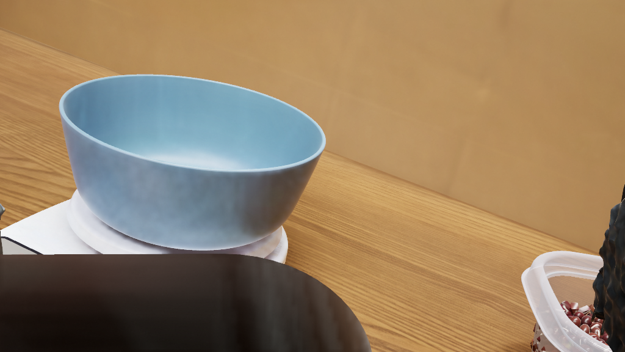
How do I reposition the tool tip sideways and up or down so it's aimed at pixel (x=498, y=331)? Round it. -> 13 centimeters right, 23 centimeters down
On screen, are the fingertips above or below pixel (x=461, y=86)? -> below
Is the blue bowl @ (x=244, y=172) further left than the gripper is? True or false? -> true
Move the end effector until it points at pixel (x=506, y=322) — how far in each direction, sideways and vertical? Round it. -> 14 centimeters right, 23 centimeters down
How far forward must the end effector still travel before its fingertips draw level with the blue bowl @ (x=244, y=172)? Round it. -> 24 centimeters
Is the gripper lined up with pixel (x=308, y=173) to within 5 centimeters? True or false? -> false
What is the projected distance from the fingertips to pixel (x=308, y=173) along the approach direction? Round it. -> 28 centimeters
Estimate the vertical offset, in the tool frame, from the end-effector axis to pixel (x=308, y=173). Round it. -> 11 centimeters down
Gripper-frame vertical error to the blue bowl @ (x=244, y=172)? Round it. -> 9 centimeters down
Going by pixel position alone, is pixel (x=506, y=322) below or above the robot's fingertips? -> below
